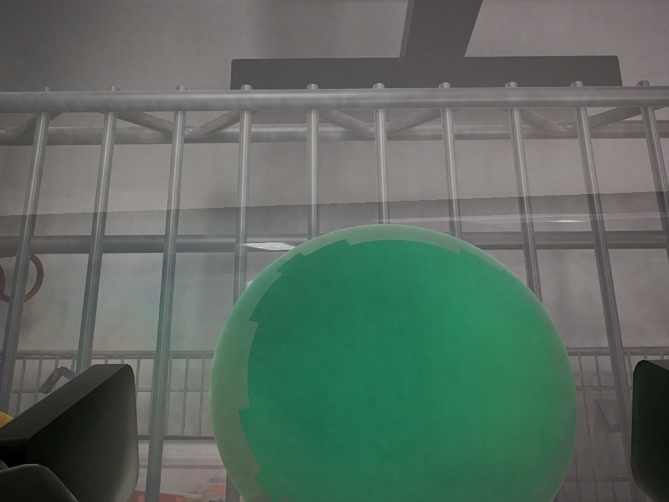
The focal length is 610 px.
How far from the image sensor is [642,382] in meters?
0.101

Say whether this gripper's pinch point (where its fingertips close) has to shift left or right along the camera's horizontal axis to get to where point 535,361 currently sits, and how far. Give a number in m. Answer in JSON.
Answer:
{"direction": "right", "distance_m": 0.022}

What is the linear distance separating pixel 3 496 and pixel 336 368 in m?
0.053

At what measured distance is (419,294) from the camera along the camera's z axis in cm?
9.2

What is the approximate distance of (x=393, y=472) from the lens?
0.085m

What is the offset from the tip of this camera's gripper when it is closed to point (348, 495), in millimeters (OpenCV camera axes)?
(-7, 7, -30)

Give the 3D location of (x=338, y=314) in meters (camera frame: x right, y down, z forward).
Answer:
(0.001, 0.009, 0.091)

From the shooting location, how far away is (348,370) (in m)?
0.087

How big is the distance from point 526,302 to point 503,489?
0.098ft

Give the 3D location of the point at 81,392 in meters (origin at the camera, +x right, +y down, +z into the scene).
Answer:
(-0.035, 0.020, 0.085)

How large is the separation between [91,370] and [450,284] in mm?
58

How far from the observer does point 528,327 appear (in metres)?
0.096

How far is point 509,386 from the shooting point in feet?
0.291

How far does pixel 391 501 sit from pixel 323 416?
1.5 centimetres

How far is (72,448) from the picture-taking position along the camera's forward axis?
7.9 cm

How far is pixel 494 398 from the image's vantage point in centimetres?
8.7

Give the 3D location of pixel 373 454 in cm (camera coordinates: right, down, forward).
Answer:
(0.5, 2.9, 8.5)

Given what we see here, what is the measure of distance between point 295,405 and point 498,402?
0.029 m

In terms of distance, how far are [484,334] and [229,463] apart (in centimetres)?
4.7

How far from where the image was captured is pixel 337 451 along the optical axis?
86 millimetres

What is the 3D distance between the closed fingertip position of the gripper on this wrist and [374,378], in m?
0.033
